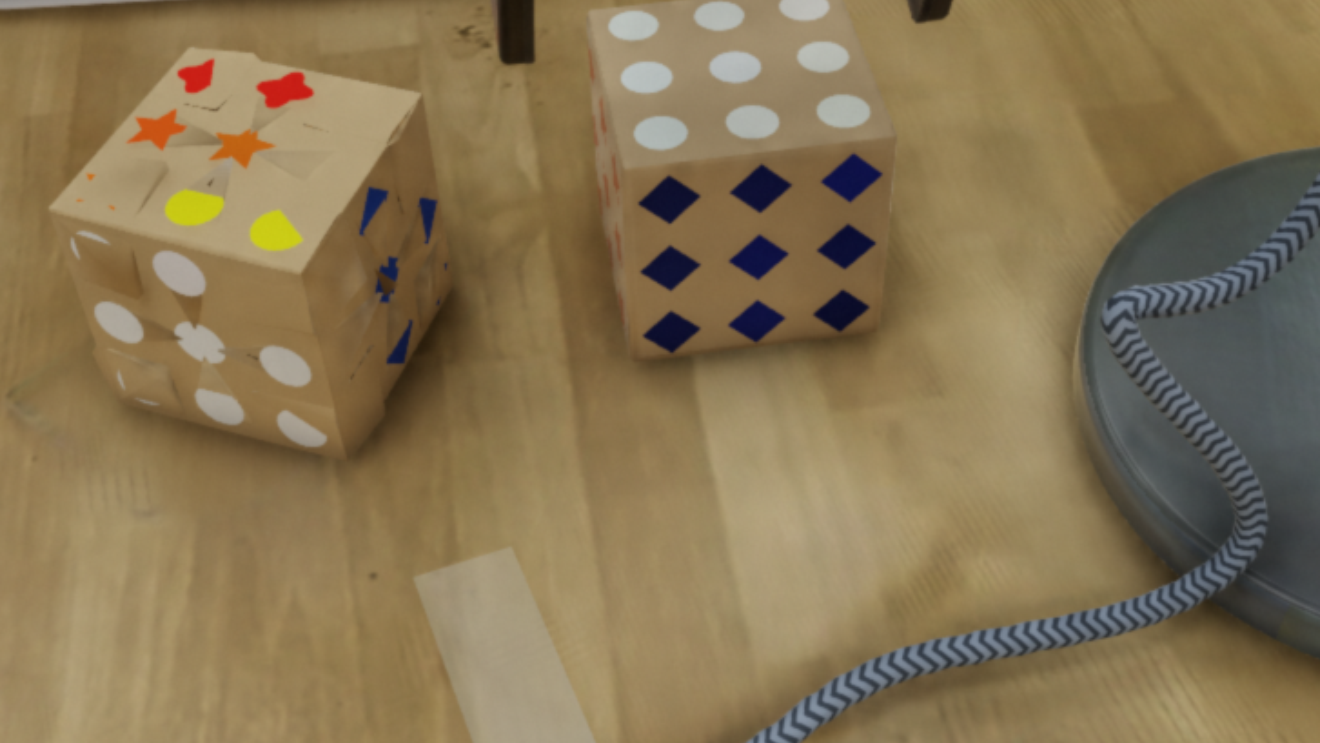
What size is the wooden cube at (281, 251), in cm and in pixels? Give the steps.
Actual size: about 8.6 cm
Edges: (59, 196), (448, 293)
Size in pixels = sqrt((448 - 59)^2 + (293 - 196)^2) = 401 px
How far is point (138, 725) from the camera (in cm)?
32.9
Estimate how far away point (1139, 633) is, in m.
0.34
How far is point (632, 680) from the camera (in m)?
0.33
